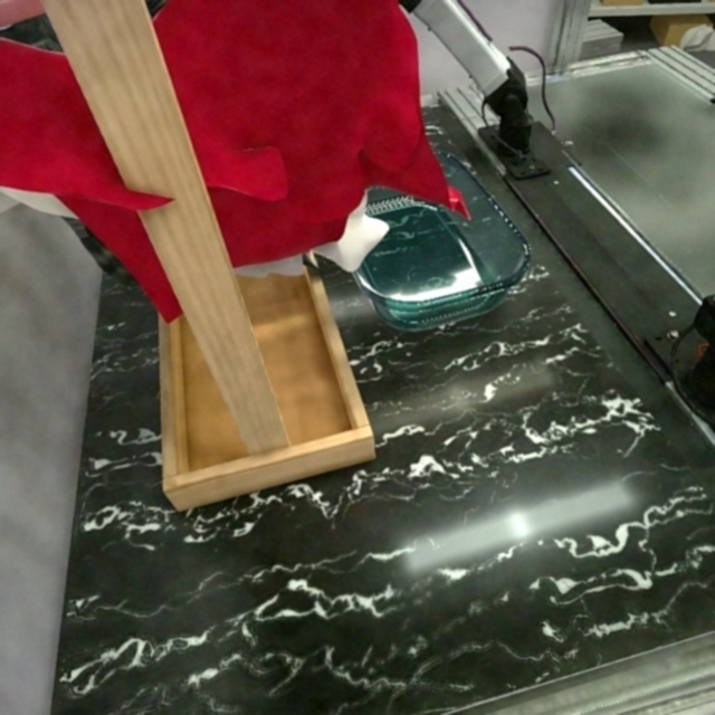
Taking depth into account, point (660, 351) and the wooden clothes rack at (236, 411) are five hundred fifty-three millimetres apart.
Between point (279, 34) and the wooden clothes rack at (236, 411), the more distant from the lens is the wooden clothes rack at (236, 411).
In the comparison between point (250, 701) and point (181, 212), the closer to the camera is point (181, 212).
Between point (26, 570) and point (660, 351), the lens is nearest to point (26, 570).
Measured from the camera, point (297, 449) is five hundred ninety-four millimetres away.
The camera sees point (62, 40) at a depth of two hundred seventy-one millimetres.
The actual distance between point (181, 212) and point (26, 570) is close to four hundred eleven millimetres.
